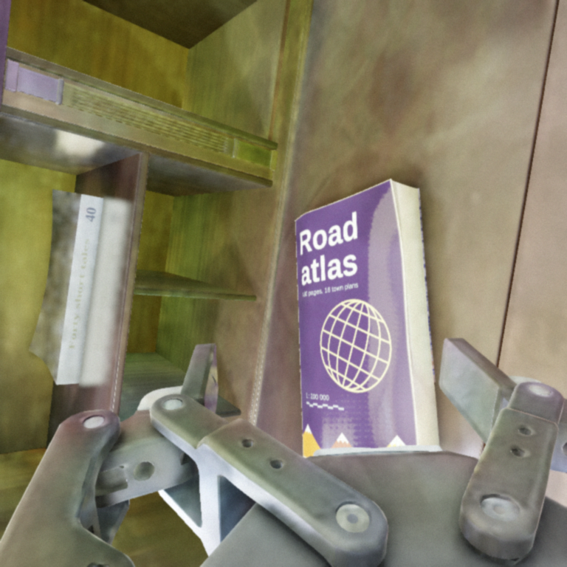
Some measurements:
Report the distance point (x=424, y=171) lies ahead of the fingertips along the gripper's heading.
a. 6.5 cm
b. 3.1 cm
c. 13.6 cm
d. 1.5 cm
c
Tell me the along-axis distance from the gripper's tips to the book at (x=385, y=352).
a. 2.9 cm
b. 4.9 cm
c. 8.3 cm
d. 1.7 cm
c
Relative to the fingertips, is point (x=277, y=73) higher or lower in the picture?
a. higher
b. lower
a
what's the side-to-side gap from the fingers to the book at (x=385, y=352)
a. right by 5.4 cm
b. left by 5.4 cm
a
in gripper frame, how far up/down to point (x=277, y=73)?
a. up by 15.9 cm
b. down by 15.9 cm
a
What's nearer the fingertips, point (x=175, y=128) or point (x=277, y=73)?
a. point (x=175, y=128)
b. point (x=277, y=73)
a
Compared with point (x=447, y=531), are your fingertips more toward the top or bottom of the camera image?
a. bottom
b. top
b
